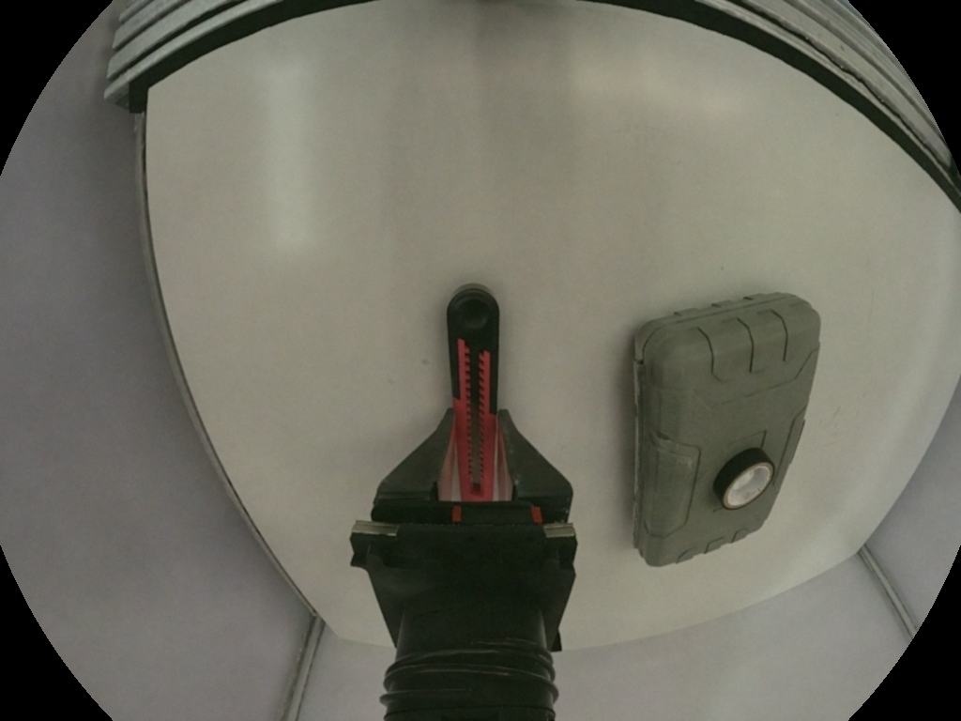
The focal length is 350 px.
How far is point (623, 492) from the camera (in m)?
0.24
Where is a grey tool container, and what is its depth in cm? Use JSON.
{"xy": [687, 378], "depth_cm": 14.6}
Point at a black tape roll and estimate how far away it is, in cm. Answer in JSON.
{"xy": [733, 480], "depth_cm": 15.8}
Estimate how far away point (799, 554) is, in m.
0.33
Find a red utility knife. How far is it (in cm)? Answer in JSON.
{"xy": [480, 310], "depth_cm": 16.3}
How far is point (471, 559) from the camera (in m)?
0.11
